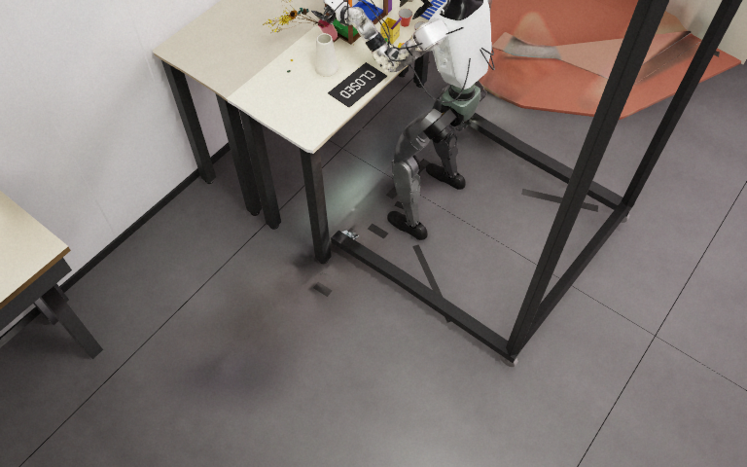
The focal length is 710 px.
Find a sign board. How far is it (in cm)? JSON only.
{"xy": [350, 91], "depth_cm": 250.1}
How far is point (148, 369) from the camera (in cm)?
276.6
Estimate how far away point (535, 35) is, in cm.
376.3
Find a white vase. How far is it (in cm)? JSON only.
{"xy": [329, 62], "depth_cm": 250.3}
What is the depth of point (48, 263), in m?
2.137
